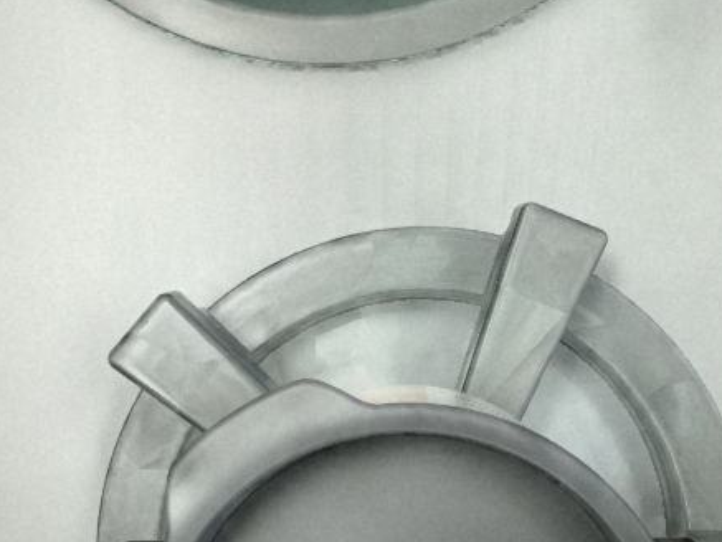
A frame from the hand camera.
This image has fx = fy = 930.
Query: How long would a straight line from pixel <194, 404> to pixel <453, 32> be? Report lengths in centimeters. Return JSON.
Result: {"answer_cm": 9.4}
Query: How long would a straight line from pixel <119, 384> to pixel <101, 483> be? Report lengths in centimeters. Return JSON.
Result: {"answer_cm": 2.1}
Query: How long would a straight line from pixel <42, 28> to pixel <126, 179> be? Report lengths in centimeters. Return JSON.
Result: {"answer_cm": 3.7}
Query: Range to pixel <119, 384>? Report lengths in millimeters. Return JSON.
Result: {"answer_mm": 200}
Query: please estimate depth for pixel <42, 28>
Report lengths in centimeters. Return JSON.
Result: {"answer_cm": 20.6}
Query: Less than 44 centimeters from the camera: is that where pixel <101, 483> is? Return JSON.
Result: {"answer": true}
